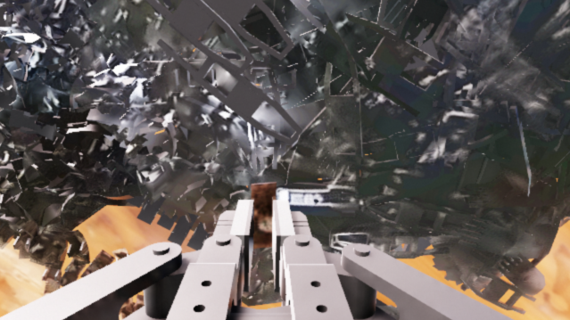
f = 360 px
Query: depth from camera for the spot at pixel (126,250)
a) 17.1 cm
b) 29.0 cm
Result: b
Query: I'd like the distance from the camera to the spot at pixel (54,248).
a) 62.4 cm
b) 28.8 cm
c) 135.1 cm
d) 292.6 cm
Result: b
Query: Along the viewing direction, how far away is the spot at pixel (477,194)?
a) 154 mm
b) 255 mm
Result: b
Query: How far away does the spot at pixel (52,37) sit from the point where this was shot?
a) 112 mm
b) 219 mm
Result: b
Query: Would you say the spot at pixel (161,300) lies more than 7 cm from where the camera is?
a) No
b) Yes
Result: b
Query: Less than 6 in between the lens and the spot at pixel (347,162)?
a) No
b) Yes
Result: a
